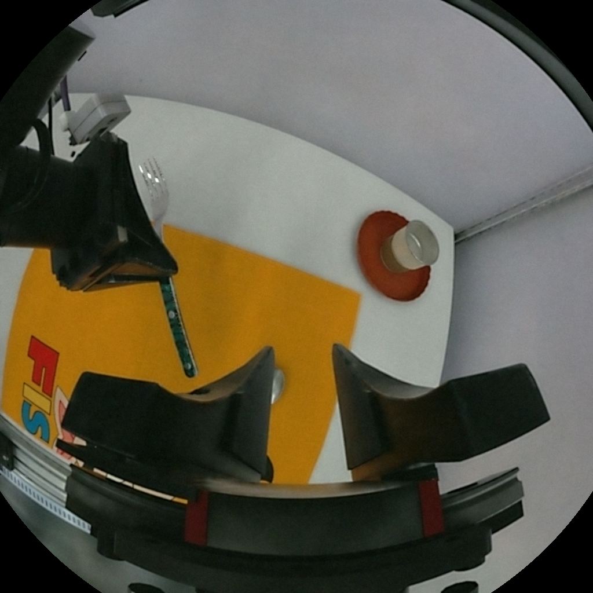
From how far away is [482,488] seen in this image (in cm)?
2.1

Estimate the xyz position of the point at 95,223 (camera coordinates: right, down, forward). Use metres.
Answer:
(-0.108, -0.039, 0.096)

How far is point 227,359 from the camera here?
1.035 feet

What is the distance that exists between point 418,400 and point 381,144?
49.4 cm

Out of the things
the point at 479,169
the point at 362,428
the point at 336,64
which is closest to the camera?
the point at 362,428

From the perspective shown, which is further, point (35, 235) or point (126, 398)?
point (35, 235)

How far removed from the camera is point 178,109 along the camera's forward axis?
1.164 ft

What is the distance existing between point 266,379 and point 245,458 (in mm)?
48

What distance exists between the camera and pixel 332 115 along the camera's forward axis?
361 mm

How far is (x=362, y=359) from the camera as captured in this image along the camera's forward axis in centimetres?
37.9

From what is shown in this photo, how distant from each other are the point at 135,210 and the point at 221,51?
0.37 m

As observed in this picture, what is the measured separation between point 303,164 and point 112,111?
356 millimetres

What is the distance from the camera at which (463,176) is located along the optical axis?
37.9cm

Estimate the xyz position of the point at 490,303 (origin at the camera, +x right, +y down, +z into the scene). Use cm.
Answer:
(42.0, 1.6, 41.4)

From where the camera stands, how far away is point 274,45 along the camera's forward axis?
0.24 metres

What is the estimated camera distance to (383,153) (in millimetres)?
411

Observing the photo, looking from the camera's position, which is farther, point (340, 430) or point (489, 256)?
point (489, 256)

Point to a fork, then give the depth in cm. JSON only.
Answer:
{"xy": [167, 283], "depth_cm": 19.0}
